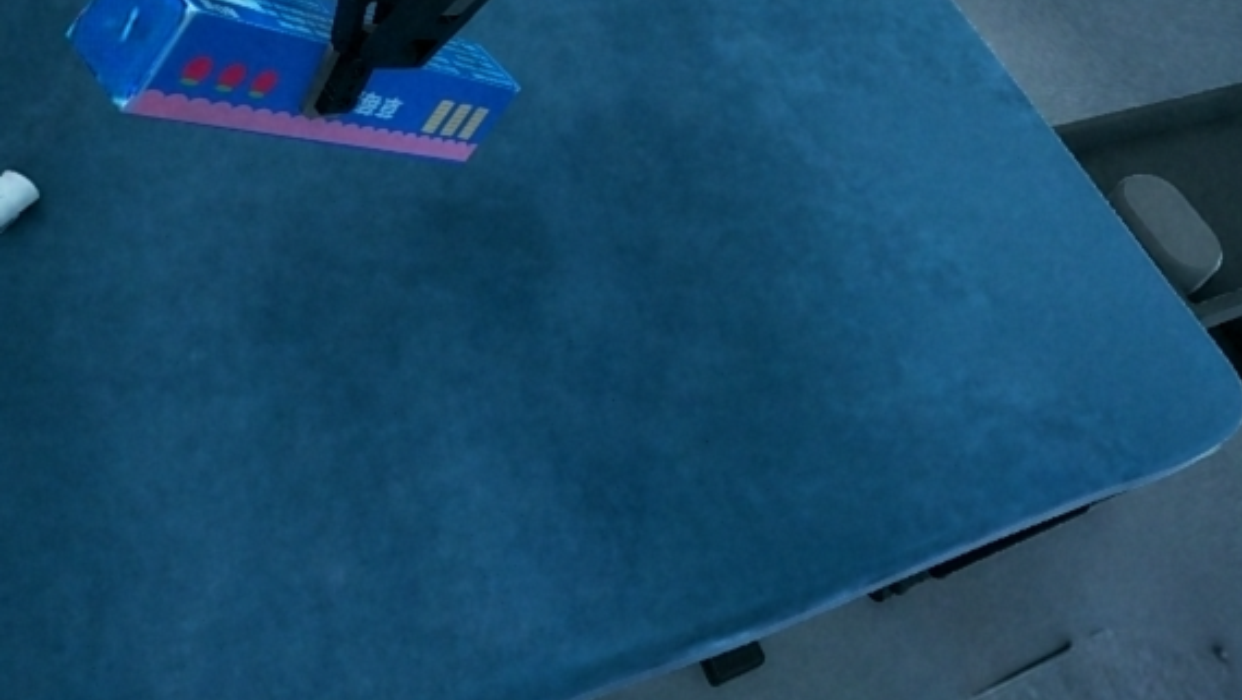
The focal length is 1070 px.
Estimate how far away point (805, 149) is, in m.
0.724
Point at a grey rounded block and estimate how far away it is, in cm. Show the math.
Pixel: (1177, 238)
Endpoints: (1127, 177), (1208, 275)
Span in pixels = √((1208 - 1127)² + (275 - 177)²) = 127 px
Physical span ≈ 9.9 cm
Distance = focal length × physical span / span in pixels = 1070 × 9.9 / 127 = 83.4 cm
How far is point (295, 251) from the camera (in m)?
0.586
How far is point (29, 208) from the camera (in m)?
0.566
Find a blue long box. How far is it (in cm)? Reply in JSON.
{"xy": [208, 55], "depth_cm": 39.5}
